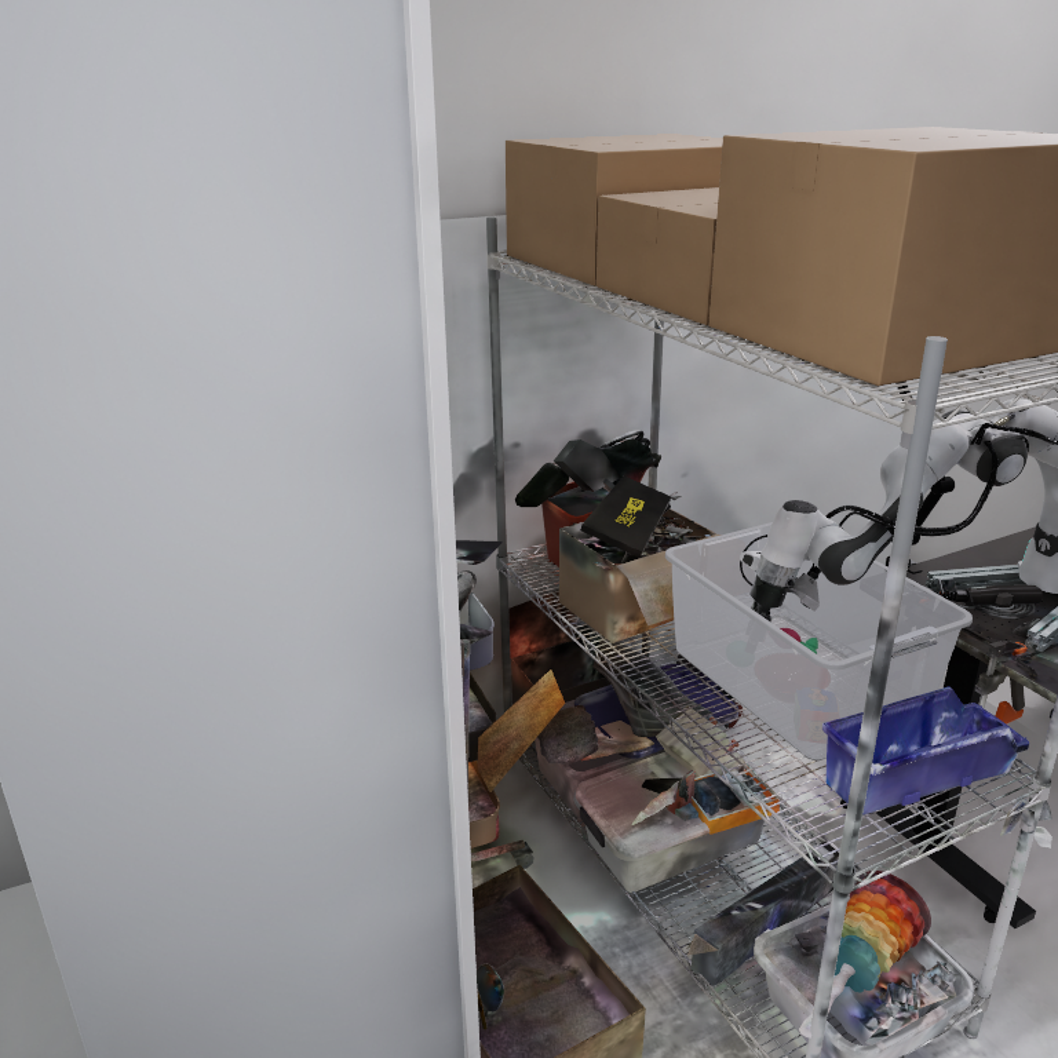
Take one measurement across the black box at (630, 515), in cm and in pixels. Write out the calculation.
Actual size ≈ 14.8 cm
Edges: (601, 501), (655, 528)
Apparent size = √((655 − 601)² + (528 − 501)²) = 60 px
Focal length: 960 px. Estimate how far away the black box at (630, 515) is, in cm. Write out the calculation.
Distance from the camera = focal length × actual size ÷ apparent size = 960 × 14.8 ÷ 60 = 236.8 cm
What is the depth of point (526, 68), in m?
2.287
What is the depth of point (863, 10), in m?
2.596
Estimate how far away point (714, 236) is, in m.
1.618
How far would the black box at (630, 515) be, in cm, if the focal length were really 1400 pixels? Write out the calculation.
Distance from the camera = focal length × actual size ÷ apparent size = 1400 × 14.8 ÷ 60 = 345.3 cm
